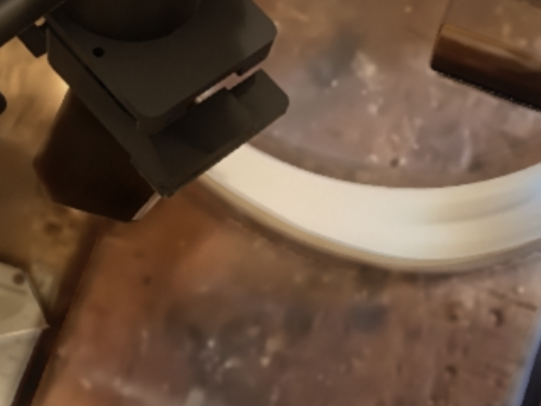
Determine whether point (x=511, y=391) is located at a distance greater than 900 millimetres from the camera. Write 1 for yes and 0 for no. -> 0
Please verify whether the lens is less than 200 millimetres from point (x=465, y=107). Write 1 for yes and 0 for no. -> 0
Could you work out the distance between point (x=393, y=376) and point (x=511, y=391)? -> Approximately 60 millimetres.
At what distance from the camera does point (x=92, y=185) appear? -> Close to 398 millimetres.
